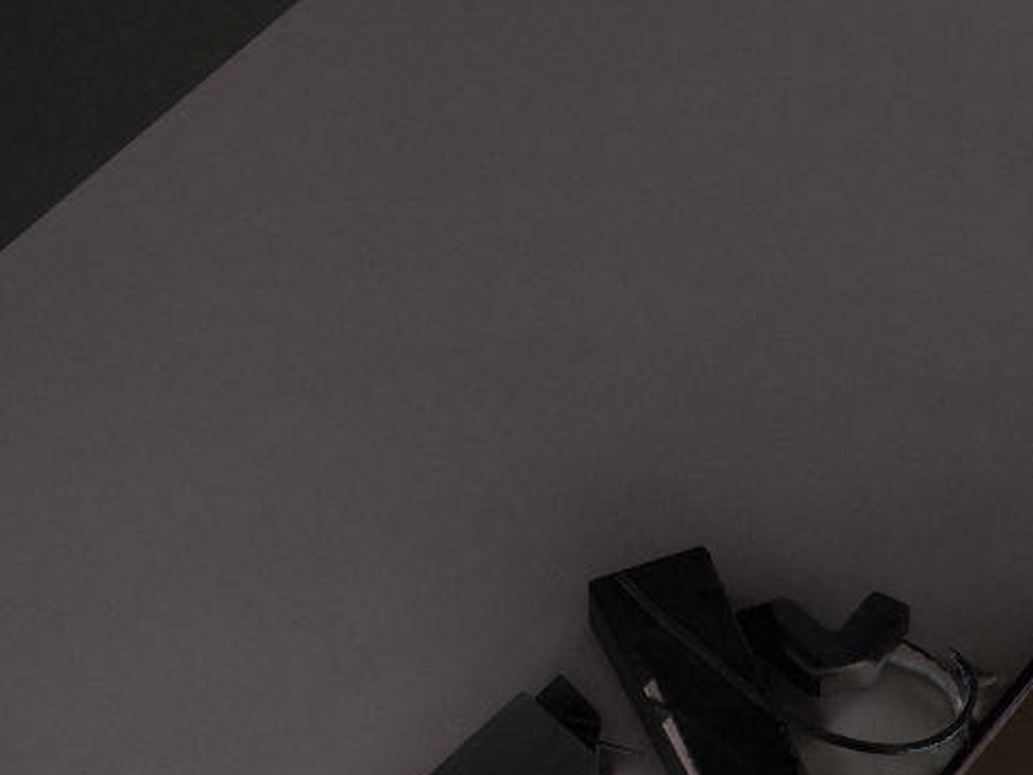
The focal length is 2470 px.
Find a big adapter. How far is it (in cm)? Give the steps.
Pixel: (754, 769)
Edges: (655, 749), (751, 698)
Size in pixels = √((751 - 655)² + (749 - 698)²) = 109 px
Physical size ≈ 6.6 cm
Depth = focal length · physical size / size in pixels = 2470 · 6.6 / 109 = 149.6 cm
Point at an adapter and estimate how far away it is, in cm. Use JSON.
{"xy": [842, 653], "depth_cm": 144.9}
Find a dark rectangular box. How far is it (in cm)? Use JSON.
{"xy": [542, 769], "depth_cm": 141.6}
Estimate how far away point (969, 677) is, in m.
1.443
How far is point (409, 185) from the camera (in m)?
1.724
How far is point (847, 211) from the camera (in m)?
1.689
